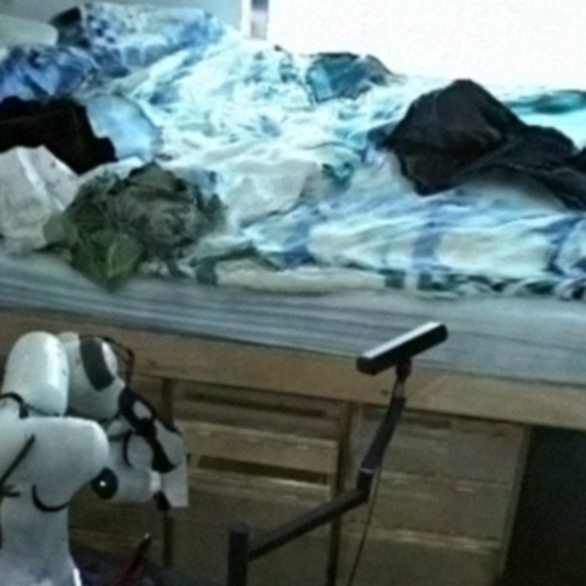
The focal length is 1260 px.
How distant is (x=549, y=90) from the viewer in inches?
143.30

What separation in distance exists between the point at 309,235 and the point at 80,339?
1.935ft

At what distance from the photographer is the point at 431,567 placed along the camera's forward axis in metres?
3.13

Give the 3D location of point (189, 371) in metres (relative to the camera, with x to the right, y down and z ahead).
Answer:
(-0.224, 0.172, 2.773)

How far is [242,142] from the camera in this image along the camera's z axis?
10.345 feet

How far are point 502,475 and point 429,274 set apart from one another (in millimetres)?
578

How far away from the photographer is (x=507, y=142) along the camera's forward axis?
10.268 ft

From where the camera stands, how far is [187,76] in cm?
342.8

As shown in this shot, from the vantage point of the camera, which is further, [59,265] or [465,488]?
[465,488]

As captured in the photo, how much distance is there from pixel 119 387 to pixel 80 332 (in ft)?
0.80

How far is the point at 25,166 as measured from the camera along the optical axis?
2.70 m

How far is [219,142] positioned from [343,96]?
509 mm

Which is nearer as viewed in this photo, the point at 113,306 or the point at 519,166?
the point at 113,306

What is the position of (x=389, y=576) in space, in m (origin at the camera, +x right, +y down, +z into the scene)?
(0.243, 0.719, 3.164)

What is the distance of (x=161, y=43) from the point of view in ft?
11.77

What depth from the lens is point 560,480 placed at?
385.3cm

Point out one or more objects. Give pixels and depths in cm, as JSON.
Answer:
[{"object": "green clothing", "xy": [142, 214], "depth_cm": 265.0}, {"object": "white clothing", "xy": [15, 198], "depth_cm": 268.7}]

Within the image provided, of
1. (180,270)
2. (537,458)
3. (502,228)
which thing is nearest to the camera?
(180,270)
